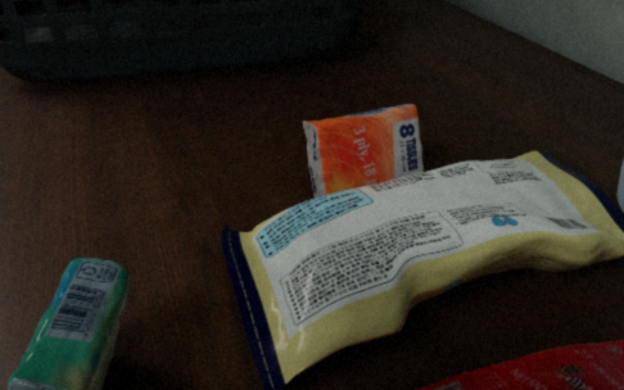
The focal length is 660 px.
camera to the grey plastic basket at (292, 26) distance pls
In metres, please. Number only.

0.63

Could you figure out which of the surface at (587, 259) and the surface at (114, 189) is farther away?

surface at (114, 189)

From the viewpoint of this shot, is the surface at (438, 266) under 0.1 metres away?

no

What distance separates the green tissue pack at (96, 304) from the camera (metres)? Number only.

0.27

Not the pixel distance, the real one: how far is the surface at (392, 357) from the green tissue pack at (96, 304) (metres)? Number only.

0.13

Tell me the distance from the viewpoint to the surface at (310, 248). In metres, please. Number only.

0.32

